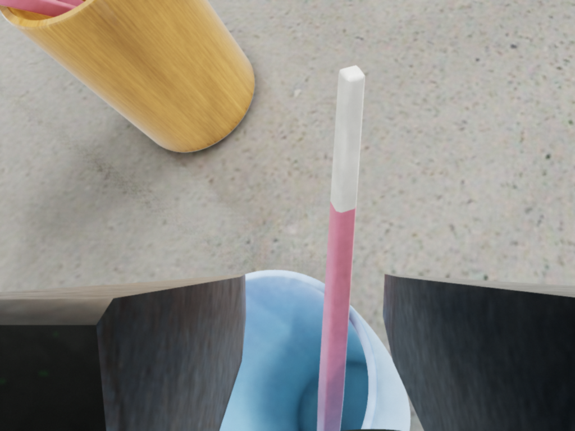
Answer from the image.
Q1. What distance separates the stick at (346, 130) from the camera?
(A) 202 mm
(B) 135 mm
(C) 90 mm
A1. (B) 135 mm

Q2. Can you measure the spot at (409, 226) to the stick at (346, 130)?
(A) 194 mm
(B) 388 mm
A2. (A) 194 mm

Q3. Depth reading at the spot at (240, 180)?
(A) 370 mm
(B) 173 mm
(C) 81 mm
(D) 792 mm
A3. (A) 370 mm

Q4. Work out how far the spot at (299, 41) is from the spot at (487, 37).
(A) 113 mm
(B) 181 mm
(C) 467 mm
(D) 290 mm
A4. (A) 113 mm

